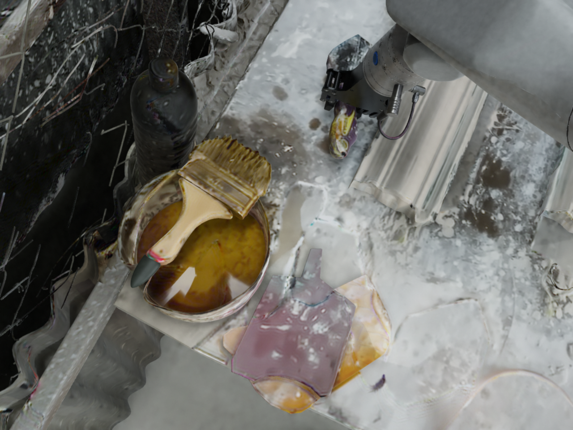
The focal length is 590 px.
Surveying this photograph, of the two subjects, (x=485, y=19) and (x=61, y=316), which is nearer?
(x=485, y=19)

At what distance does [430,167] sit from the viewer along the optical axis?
725 millimetres

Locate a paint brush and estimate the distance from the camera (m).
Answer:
(235,184), 0.626 m

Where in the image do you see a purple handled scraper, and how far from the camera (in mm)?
(340, 137), 697 mm

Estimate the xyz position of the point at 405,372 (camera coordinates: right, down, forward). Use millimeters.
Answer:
(132, 174, 650)

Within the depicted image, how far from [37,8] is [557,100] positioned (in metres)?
0.589

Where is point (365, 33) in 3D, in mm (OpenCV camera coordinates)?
(111, -254, 818)

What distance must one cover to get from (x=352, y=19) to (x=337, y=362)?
1.561ft

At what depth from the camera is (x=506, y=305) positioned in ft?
2.256

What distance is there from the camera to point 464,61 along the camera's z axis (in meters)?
0.387

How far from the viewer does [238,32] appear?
86.8cm

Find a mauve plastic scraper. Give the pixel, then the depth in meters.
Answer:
(316, 330), 0.653 meters

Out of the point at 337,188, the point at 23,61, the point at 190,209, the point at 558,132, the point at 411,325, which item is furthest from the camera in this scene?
the point at 337,188

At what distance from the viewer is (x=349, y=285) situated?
2.226ft

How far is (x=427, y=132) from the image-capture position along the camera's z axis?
73.4 cm

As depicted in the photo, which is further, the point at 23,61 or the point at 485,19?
the point at 23,61

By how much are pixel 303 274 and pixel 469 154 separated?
27.4 centimetres

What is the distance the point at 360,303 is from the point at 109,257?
32.0 centimetres

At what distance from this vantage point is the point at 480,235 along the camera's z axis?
0.718 meters

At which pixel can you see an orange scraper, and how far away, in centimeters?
(360, 291), 67.7 centimeters

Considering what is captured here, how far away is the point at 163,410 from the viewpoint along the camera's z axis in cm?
129.8
